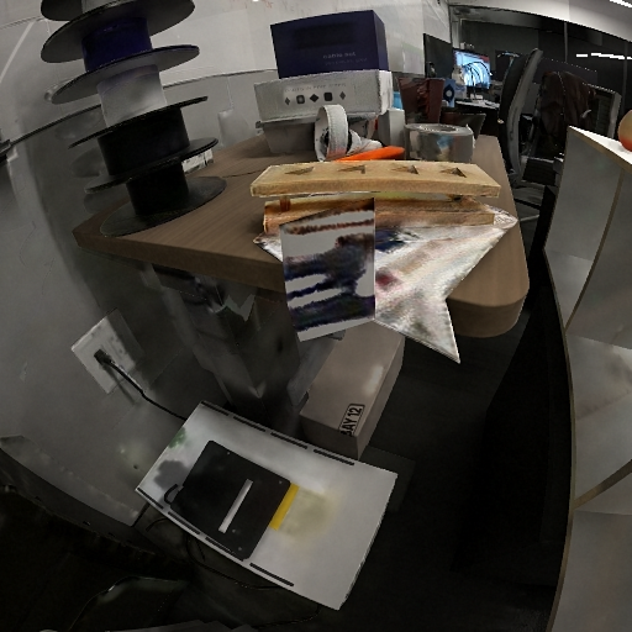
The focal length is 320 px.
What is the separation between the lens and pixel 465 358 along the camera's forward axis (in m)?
1.023

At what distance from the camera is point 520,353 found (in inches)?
24.79

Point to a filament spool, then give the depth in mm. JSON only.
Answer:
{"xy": [121, 38], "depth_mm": 216}

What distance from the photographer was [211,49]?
561 millimetres

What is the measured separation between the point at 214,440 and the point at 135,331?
1.019 feet

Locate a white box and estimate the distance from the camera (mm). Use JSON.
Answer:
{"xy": [328, 91], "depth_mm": 416}

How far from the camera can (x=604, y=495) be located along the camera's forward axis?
19.6 centimetres

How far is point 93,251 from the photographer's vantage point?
0.497 metres

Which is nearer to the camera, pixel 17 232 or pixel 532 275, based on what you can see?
pixel 17 232

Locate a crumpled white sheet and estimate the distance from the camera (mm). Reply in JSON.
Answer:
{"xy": [378, 286], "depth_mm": 200}

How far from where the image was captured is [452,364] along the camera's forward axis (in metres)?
1.013

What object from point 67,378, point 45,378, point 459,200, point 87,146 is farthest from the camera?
point 67,378

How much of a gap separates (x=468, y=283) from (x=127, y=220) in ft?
1.392

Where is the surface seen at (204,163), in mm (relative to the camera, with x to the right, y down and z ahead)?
(-216, -295, 547)

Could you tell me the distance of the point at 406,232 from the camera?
251 mm

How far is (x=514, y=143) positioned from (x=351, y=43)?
102.1 cm

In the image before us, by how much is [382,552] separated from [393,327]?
72.0 centimetres

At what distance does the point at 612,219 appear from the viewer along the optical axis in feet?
0.932

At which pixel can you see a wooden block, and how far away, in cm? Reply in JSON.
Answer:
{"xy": [431, 185], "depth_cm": 23.4}

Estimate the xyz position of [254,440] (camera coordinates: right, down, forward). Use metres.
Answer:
(-0.104, 0.212, 0.512)

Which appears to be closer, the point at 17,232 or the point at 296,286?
the point at 296,286
